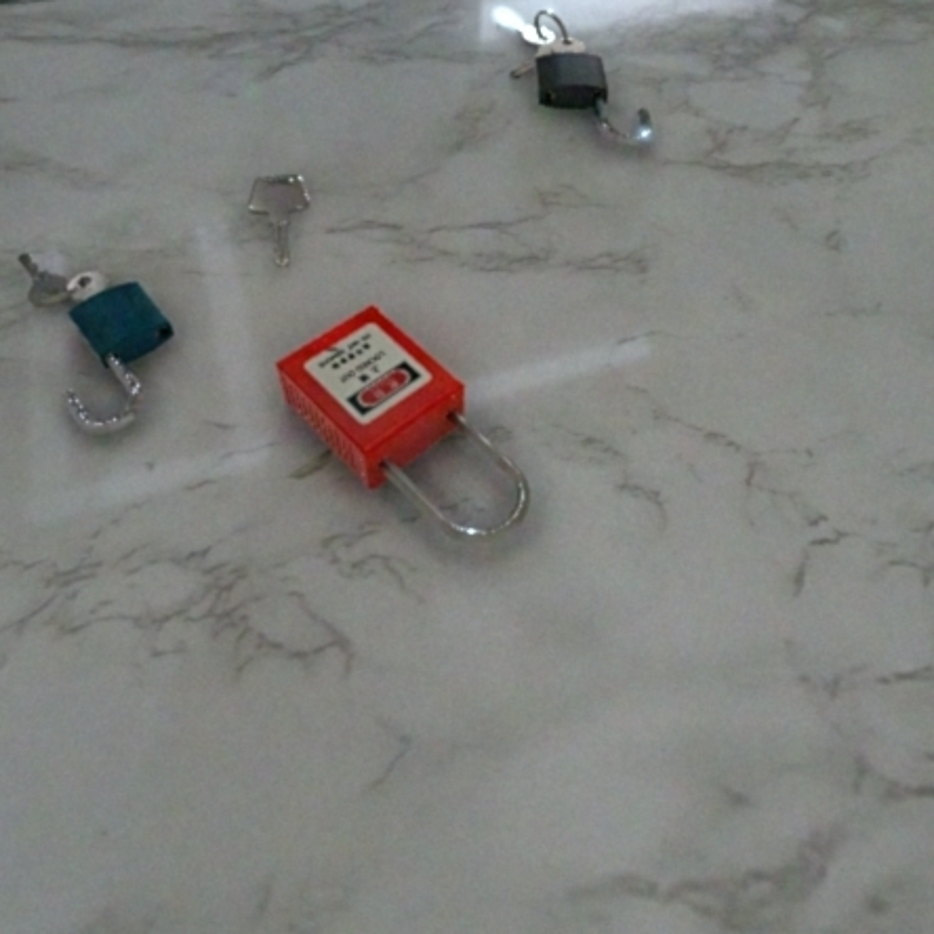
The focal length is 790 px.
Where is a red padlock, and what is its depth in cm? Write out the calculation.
Pixel: (398, 388)
Endpoints: (319, 334), (509, 534)
Apparent size = √((509 - 319)² + (534 - 334)²) = 276 px
Physical size ≈ 8.6 cm
Depth = focal length · physical size / apparent size = 790 · 8.6 / 276 = 24.6 cm
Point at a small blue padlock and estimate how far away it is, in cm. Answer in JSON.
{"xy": [112, 327], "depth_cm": 25.7}
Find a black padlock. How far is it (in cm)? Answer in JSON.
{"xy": [569, 76], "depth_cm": 35.9}
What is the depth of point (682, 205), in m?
0.330
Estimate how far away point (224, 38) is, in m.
0.386
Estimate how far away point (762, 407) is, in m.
0.268
